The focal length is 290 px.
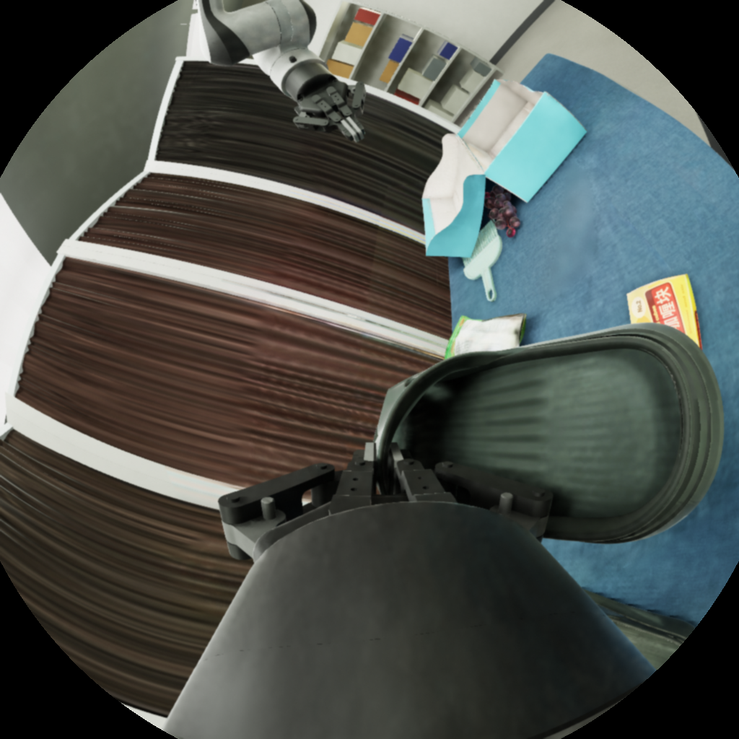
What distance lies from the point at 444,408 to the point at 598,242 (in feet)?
1.075

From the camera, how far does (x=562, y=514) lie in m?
0.092

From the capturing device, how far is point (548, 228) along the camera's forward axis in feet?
1.186

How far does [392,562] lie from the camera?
30 mm

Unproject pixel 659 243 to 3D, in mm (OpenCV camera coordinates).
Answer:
(329, -143, 182)

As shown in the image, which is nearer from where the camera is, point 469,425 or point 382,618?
point 382,618

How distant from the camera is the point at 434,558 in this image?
1.18 inches

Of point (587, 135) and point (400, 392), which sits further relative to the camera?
point (587, 135)

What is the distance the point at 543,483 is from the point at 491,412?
5.4cm

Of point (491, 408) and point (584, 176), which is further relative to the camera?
point (584, 176)

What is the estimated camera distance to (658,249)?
0.184 metres

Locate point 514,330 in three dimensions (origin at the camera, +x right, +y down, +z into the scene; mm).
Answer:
(207, -55, 370)

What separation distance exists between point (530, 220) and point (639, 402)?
0.473 metres

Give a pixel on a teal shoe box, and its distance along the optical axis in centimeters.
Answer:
(514, 138), 31.3 centimeters

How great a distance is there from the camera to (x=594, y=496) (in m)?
0.079

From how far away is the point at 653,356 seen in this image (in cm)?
6.0

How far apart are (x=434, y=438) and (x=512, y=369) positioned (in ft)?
0.297

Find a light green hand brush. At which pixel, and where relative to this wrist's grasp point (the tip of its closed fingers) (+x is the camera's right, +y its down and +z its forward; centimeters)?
[489,243], offset (23.0, -30.5, 32.4)

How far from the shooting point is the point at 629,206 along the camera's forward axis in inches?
8.49
